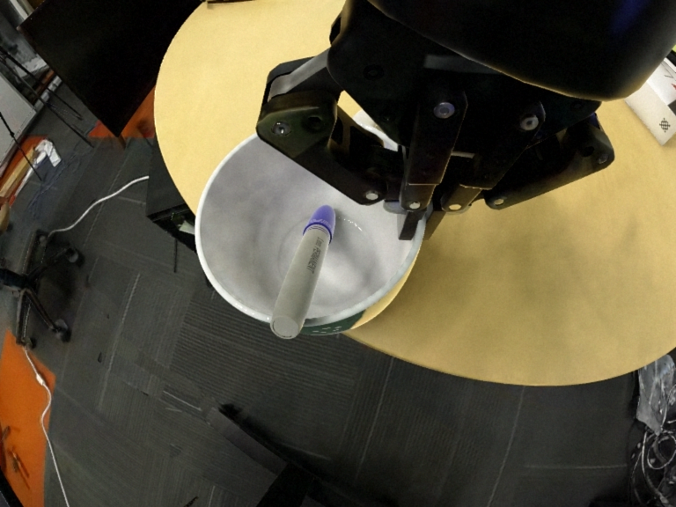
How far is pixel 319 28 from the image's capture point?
1.165ft

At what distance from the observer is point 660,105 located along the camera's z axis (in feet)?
0.748

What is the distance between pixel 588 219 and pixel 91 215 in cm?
169.6

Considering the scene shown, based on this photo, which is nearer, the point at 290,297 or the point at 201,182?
the point at 290,297

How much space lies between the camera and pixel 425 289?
0.229 m

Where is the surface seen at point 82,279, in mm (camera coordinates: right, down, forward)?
(-1114, 113, 1071)

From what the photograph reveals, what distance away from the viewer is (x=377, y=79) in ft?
0.230

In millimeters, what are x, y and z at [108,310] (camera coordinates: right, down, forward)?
(-902, 223, 1013)

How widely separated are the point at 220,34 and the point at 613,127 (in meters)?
0.561

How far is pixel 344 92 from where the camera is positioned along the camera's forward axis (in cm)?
30.3

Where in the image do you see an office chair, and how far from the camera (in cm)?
(21,289), 91.2 cm

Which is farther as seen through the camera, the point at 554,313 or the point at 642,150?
the point at 642,150

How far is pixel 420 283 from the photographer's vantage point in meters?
0.230

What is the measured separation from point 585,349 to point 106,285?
4.670ft

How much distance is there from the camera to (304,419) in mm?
850

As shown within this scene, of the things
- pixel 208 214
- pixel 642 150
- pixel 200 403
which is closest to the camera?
pixel 208 214

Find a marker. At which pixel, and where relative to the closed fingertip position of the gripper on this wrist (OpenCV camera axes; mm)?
[291,308], offset (-58, 37, -54)

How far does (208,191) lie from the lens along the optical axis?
0.534 ft

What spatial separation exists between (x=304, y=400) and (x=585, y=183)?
874mm
